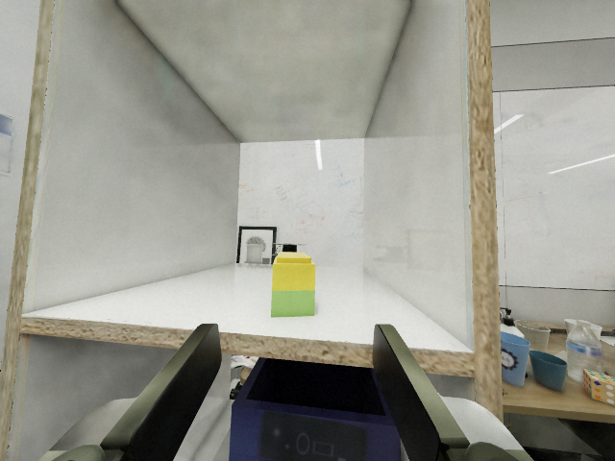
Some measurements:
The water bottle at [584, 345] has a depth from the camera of 22.7 inches.
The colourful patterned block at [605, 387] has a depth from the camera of 20.0 inches.
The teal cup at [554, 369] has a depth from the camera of 21.4 inches.
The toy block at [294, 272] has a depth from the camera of 5.3 inches.
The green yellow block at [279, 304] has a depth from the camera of 5.2 inches.
